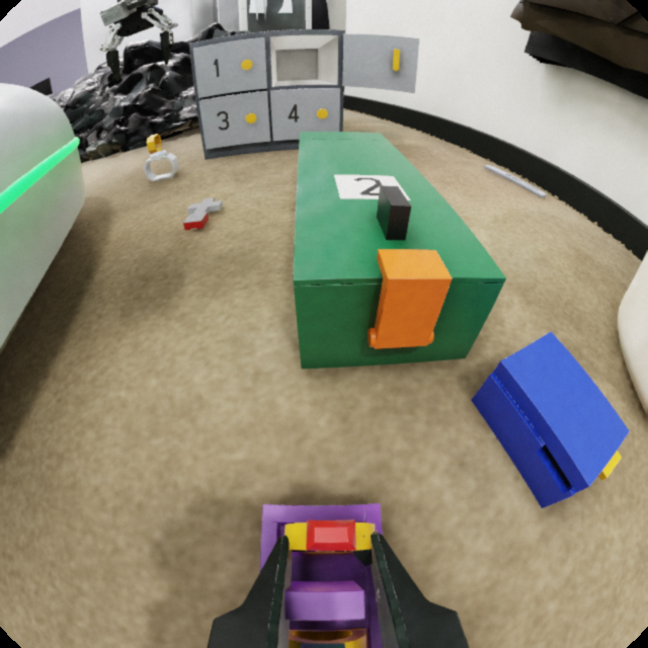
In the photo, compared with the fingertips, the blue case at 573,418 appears higher.
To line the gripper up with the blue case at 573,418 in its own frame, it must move 0.8 inches up.
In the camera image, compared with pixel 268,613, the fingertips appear higher.
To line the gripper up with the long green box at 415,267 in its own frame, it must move 3.0 inches up.
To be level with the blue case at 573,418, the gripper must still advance 0.8 inches.
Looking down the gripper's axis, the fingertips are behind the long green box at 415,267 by 1.8 inches.
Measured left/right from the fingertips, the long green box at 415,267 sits 1.2 inches right.
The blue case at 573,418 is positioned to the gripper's right.
